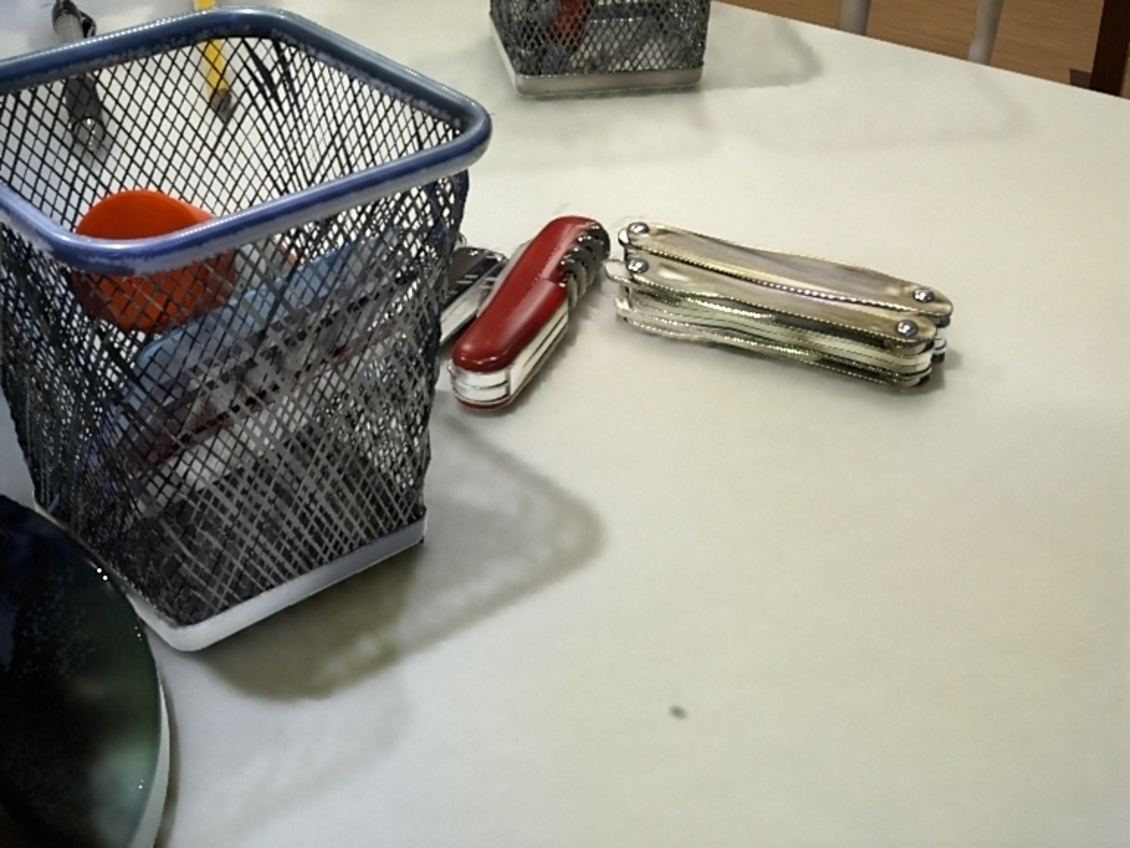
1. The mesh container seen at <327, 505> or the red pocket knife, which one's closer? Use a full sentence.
Comparing how far the red pocket knife and the mesh container seen at <327, 505> are from the camera, the nearer is the mesh container.
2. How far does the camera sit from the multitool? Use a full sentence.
The multitool sits 50.9 cm from the camera.
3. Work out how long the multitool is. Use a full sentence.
The real-world length of the multitool comes to approximately 9.9 cm.
